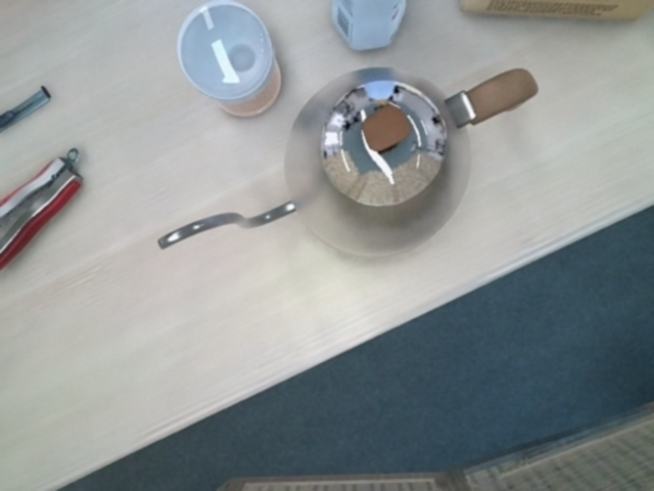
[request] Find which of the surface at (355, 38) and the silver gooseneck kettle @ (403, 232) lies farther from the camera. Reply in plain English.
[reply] Of the surface at (355, 38) and the silver gooseneck kettle @ (403, 232), the one farther from the camera is the surface at (355, 38).
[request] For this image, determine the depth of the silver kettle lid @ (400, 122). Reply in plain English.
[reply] The camera is separated from the silver kettle lid @ (400, 122) by 27.4cm.
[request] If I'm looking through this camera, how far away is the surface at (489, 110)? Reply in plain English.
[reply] The depth of the surface at (489, 110) is 32.1cm.
